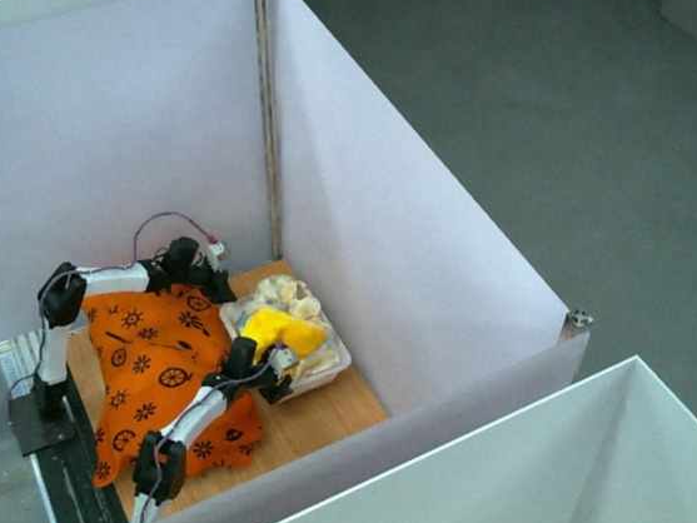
Which has the larger depth value, point (28, 418) or point (581, 401)?
A) point (28, 418)
B) point (581, 401)

A)

Guess how far point (205, 128) is from the lens.
A) 2.30 m
B) 4.46 m

A)

Please tell me the depth of point (132, 466) as seen from the camera.
A) 0.22 m
B) 2.19 m
C) 1.01 m
D) 0.47 m

B)

How far does the camera sit from point (255, 396)?
A) 2.34 m
B) 4.89 m

A)

Camera-to-point (170, 133) range?
A) 1.34 m
B) 2.26 m

B)

